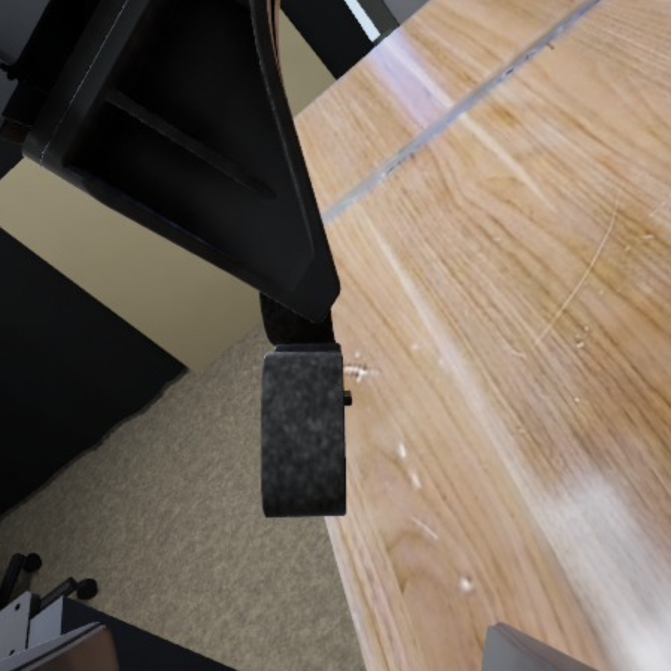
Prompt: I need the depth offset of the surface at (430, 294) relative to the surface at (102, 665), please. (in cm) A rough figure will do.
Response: With the surface at (102, 665) set to zero depth, the surface at (430, 294) sits at 37 centimeters.

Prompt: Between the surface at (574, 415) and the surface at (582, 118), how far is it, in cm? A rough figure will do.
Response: The distance from the surface at (582, 118) to the surface at (574, 415) is 23 centimeters.

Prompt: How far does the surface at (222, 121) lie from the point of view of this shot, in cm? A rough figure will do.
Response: Seen from the camera, the surface at (222, 121) lies at a depth of 19 centimeters.

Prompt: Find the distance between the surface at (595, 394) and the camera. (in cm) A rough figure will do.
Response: From the viewpoint of this photo, the surface at (595, 394) is 36 centimeters away.

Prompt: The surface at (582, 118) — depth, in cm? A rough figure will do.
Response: From the look of it, the surface at (582, 118) is 49 centimeters from the camera.

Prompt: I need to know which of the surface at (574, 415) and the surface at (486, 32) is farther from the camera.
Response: Of the surface at (574, 415) and the surface at (486, 32), the more distant from the viewpoint is the surface at (486, 32).

